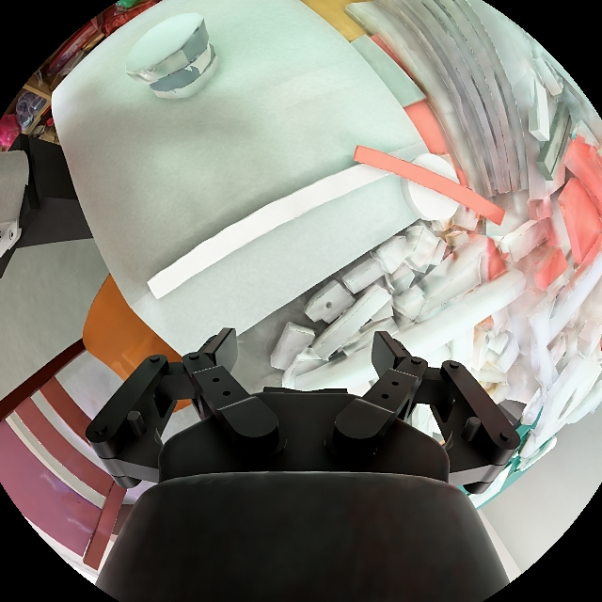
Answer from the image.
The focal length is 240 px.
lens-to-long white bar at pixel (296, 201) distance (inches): 8.0
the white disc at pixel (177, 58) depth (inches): 4.4
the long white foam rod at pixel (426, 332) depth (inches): 8.6
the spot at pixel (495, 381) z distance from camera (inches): 11.5
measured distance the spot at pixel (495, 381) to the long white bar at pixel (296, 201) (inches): 15.7
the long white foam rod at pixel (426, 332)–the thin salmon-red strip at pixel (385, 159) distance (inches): 6.8
